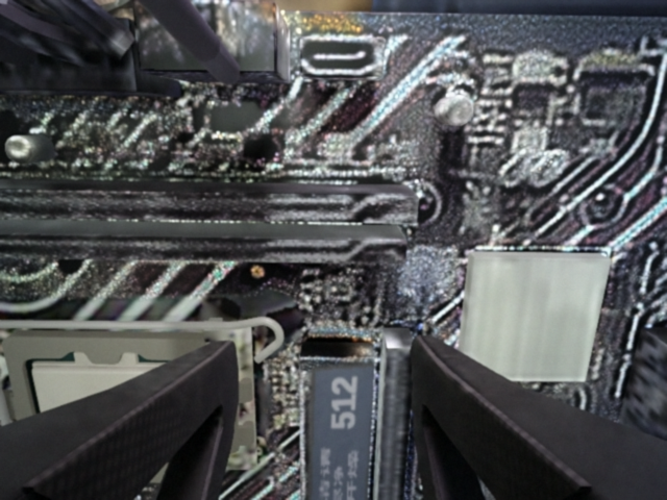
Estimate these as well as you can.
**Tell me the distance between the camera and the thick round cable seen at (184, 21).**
2.3 inches

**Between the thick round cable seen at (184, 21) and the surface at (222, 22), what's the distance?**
0.7 inches

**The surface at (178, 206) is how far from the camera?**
3.7 inches

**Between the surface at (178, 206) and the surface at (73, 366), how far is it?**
2.3 inches

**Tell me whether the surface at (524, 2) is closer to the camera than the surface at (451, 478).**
no

